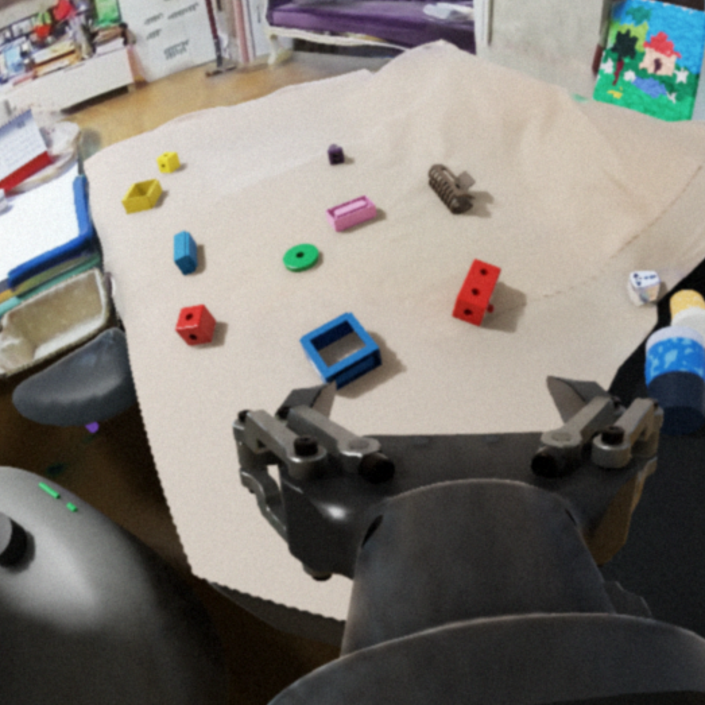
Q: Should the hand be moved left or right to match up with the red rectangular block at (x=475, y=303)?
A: right
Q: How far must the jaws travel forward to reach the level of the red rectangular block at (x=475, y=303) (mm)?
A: 311
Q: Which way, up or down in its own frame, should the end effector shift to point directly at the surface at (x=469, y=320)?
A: down
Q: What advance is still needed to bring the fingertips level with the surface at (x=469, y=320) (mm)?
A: 328
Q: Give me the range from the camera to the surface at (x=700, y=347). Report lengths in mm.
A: 519
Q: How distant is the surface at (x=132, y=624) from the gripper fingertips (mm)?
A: 431
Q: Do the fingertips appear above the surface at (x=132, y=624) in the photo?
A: yes
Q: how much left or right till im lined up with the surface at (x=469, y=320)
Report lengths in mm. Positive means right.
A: +48
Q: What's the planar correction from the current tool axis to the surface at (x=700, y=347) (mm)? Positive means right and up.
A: +320, -60
